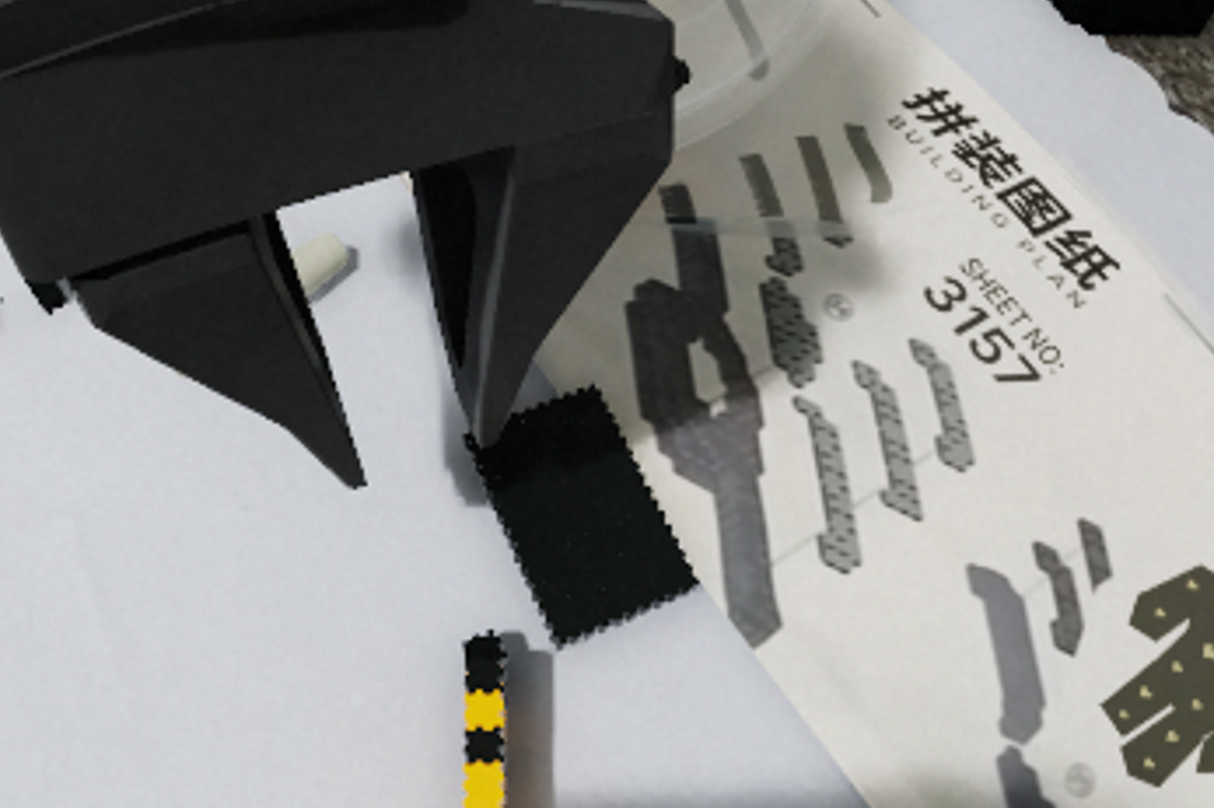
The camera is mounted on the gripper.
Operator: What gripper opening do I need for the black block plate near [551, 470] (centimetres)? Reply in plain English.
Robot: Best guess: 3.2 cm.
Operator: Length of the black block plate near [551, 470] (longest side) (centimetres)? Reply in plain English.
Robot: I'd guess 5.1 cm.
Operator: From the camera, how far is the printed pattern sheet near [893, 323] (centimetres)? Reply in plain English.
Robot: Approximately 22.2 cm.
